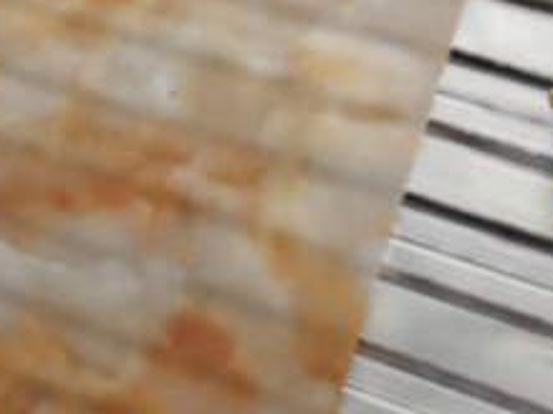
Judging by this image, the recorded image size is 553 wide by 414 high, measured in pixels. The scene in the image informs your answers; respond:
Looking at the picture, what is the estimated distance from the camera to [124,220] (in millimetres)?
828

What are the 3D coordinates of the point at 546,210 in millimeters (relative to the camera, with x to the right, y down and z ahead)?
(136, 2, 769)

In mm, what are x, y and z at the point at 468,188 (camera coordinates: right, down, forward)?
(99, -10, 783)

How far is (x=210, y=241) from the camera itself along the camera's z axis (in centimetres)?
81.3

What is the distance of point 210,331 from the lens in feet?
2.629

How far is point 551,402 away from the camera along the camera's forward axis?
2.454ft

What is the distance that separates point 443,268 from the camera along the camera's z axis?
77.7cm

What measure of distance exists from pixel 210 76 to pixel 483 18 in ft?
0.498

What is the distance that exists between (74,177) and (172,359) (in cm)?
11.9

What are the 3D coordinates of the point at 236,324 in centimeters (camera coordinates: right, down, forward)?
(-2.1, 6.2, 79.9)

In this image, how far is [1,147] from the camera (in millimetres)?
859

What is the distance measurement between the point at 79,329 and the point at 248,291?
0.097m

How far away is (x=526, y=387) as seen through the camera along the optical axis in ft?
2.470

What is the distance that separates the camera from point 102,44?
0.856 m

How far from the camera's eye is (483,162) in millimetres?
783

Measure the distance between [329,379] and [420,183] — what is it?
4.41 inches
